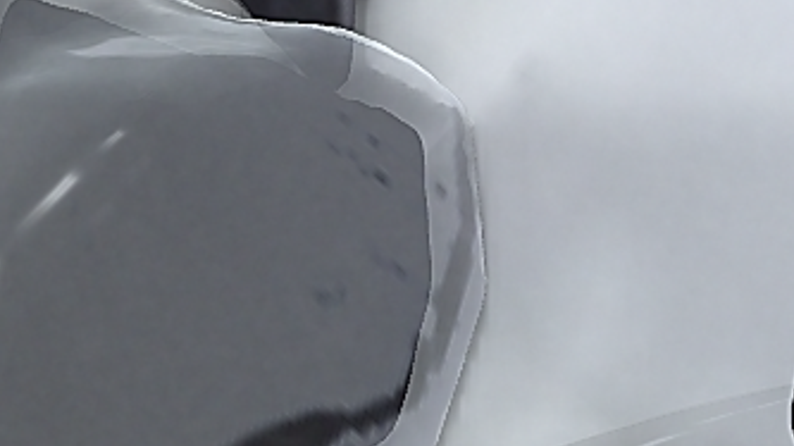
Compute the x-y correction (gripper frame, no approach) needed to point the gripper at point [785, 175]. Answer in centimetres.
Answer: 9.3 to the right, then 2.6 down
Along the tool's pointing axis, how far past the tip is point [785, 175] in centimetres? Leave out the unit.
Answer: 9.8
